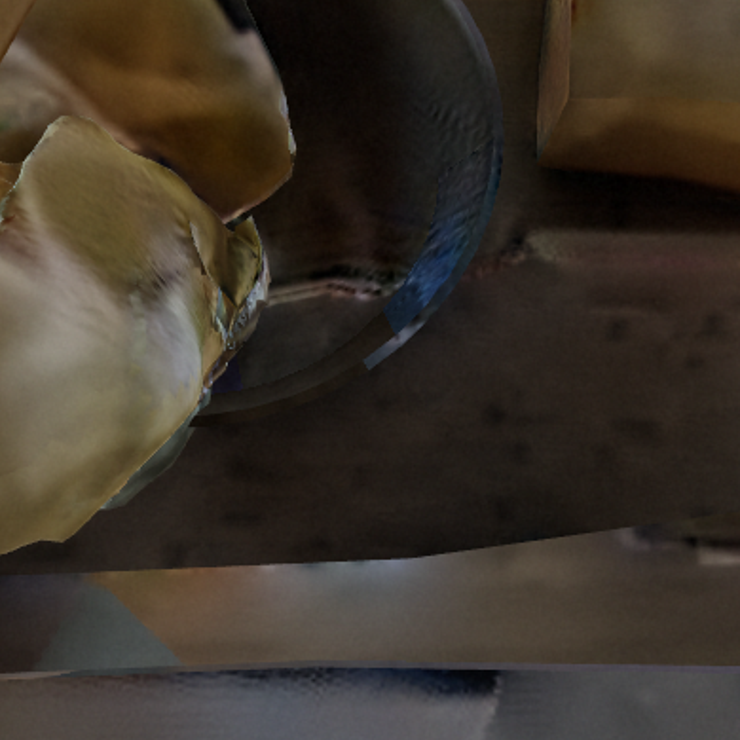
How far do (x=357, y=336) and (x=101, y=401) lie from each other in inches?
3.74

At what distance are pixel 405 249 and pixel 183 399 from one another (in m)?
0.10

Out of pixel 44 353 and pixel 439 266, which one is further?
pixel 439 266

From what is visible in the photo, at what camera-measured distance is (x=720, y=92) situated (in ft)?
0.70

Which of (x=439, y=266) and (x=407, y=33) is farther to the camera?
(x=407, y=33)

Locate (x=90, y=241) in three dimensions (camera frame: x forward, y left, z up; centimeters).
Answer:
(14.0, 4.7, 2.1)

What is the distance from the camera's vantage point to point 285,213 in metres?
0.23

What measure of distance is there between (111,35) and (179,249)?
0.174 ft

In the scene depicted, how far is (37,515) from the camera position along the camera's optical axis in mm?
119

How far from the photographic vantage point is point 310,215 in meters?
0.23

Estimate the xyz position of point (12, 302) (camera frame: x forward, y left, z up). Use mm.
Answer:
(119, 51, 10)

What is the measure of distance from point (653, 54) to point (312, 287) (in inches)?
4.02

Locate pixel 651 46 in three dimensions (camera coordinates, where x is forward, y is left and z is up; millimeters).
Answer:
(223, -69, 80)

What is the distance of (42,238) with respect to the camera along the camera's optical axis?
0.427 feet

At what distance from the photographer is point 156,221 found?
164mm

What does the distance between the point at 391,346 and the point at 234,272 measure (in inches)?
1.58

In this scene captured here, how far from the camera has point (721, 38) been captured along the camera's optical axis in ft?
0.71

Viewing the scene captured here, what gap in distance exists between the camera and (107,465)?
12.4 centimetres

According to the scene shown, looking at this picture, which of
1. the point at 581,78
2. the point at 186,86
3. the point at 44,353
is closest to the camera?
the point at 44,353

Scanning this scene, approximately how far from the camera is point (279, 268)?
0.743ft

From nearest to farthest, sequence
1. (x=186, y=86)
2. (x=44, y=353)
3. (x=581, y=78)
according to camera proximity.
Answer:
(x=44, y=353) < (x=186, y=86) < (x=581, y=78)

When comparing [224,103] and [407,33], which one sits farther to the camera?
[407,33]

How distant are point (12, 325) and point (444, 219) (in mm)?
124
